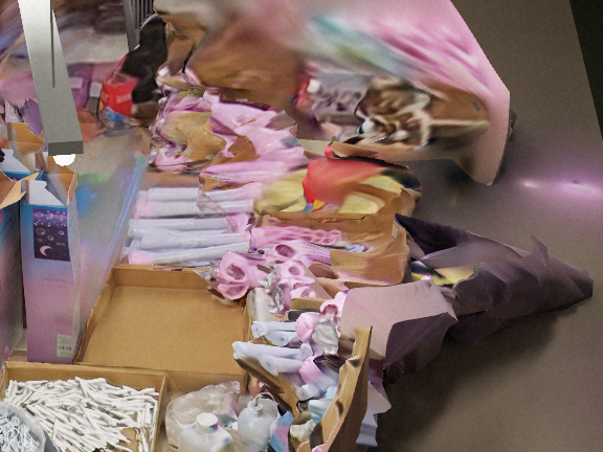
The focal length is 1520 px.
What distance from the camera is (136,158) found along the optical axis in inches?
158.47

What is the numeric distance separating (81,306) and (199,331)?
287 mm

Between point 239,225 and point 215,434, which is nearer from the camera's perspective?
point 215,434

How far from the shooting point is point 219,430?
2.89 meters

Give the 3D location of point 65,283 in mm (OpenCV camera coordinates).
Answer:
(-498, 120, 3189)

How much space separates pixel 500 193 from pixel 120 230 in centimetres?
101.1

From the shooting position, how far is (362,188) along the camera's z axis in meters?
3.79

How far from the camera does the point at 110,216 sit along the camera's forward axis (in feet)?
12.45

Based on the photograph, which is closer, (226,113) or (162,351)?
(162,351)

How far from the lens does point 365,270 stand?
350.9 cm

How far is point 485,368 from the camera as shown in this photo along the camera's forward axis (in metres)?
3.40

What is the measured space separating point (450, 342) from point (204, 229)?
680 millimetres

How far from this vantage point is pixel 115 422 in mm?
3138

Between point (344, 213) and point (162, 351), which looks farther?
point (344, 213)

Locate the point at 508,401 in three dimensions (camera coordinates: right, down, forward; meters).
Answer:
(0.451, 0.383, 3.313)

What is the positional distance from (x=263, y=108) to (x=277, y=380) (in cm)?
123.5

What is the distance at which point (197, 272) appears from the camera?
11.282 feet

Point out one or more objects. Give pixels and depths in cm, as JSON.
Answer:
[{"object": "open box", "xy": [45, 276], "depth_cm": 317.9}, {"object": "white plastic bottle", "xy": [259, 433], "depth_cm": 296.7}]
